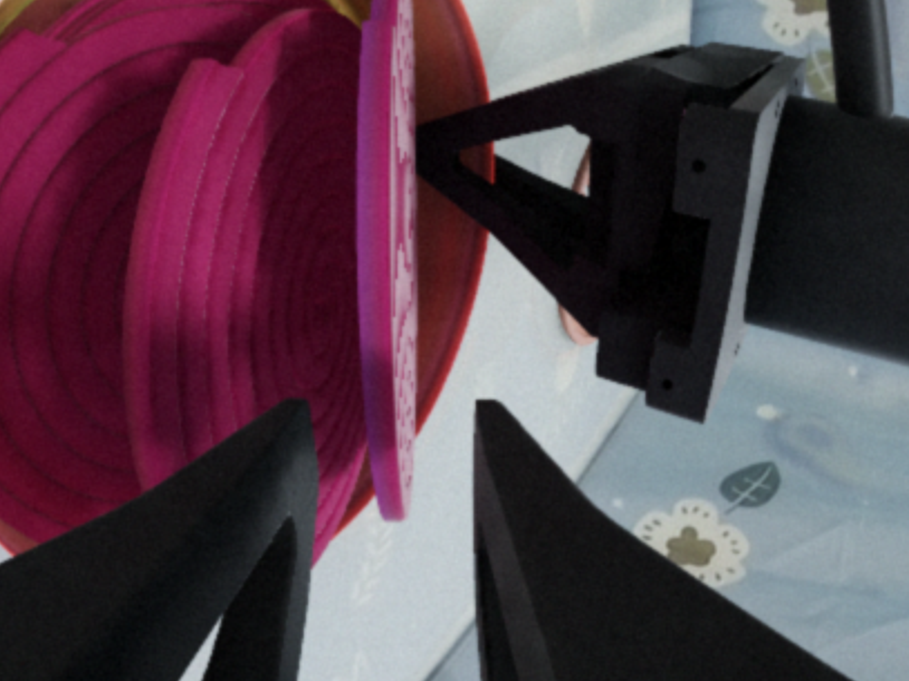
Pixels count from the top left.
1. What's the approach distance from the fingertips to the magenta mosquito coil seen at 376,144?
around 18mm
2. What's the approach distance from the fingertips to the surface at 445,14?
around 114mm
3. What's the approach distance from the fingertips to the surface at 264,242?
around 32mm
